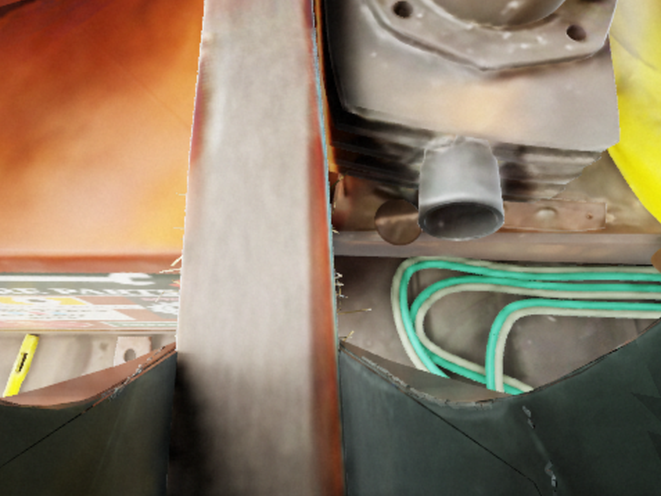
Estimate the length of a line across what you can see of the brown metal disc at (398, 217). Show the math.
Real span ≈ 2.6 cm
Edge pixels: (398, 199), (398, 245)
Span in pixels = 245 - 199 = 46 px
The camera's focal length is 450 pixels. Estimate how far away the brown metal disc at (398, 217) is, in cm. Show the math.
Depth = focal length × real span / span in pixels = 450 × 2.6 / 46 = 25.4 cm
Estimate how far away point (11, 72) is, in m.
0.17
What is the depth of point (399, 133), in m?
0.18
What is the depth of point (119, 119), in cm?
16.8
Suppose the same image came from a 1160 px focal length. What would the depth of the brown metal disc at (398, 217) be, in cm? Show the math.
Depth = focal length × real span / span in pixels = 1160 × 2.6 / 46 = 65.6 cm
